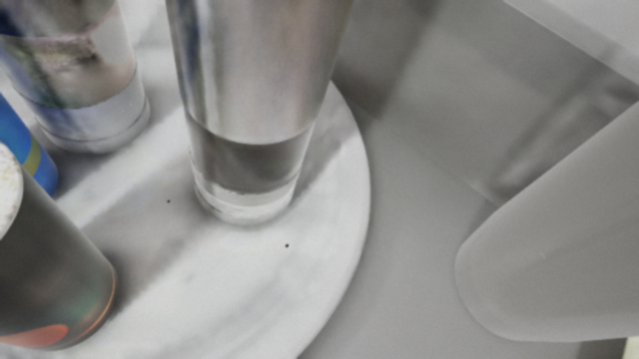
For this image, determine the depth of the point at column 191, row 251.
17.2 cm, roughly.
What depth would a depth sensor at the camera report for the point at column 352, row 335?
Roughly 17.2 cm.
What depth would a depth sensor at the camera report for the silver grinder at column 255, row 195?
About 15.5 cm.
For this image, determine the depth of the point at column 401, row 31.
About 18.6 cm.
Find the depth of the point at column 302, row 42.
About 8.9 cm.
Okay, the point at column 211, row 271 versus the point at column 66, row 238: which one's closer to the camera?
Should be the point at column 66, row 238.
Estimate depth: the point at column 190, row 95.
11.3 cm from the camera.
